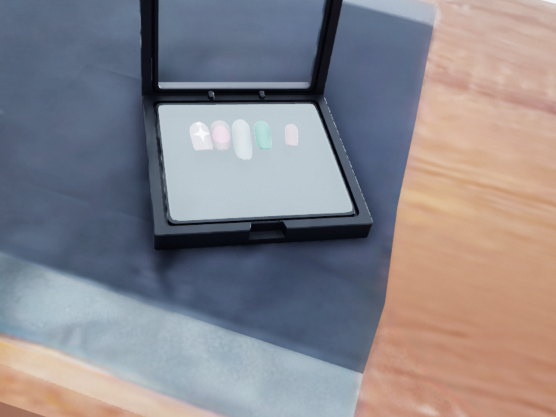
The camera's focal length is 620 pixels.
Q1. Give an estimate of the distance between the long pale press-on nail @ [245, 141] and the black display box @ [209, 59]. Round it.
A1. roughly 5 cm

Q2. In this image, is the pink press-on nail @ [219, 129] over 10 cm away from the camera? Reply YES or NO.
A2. YES

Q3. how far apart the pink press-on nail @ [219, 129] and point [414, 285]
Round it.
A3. roughly 11 cm

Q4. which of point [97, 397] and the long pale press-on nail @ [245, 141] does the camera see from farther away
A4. the long pale press-on nail @ [245, 141]

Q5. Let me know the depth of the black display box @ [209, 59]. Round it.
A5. roughly 30 cm

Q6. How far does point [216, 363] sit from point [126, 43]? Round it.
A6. roughly 20 cm

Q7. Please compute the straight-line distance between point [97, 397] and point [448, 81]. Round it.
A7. roughly 27 cm

